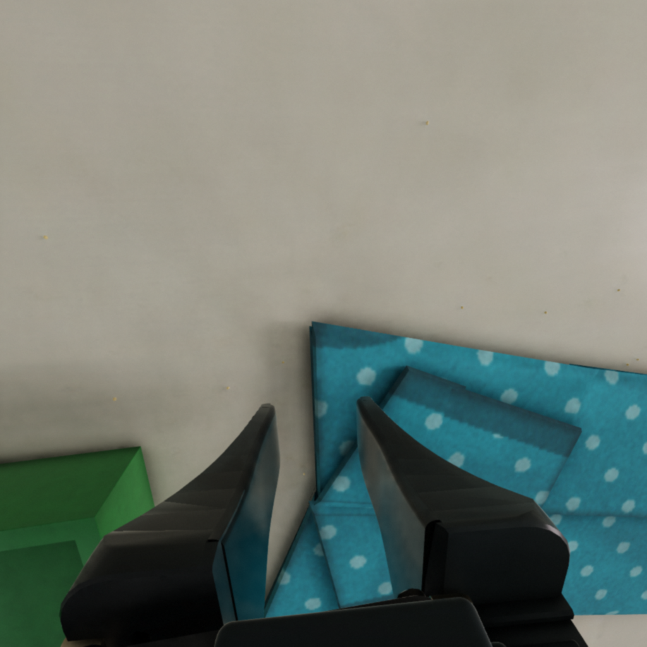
The horizontal and vertical correction to target the spot at pixel (266, 334) is 0.020 m left and 0.023 m up.
Centering the claw on the spot at pixel (518, 39) means moving it 0.081 m right and 0.136 m up.
Measured left/right from the fingertips, the spot at pixel (355, 224) sits 0.018 m right.
In image space, the end effector points at the spot at pixel (355, 224) after moving up.
